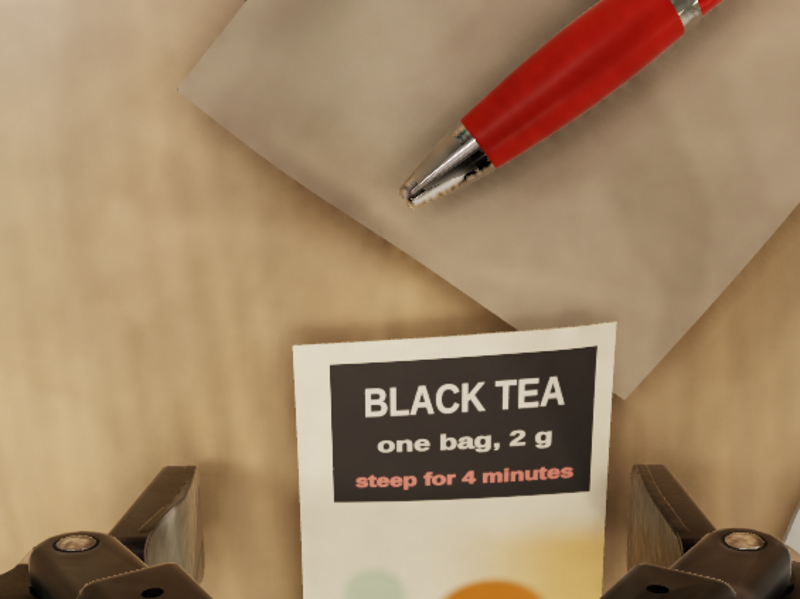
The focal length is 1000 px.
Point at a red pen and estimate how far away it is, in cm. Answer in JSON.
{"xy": [625, 31], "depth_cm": 15.5}
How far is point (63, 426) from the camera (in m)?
0.18
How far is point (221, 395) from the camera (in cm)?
18.4
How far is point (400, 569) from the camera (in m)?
0.18
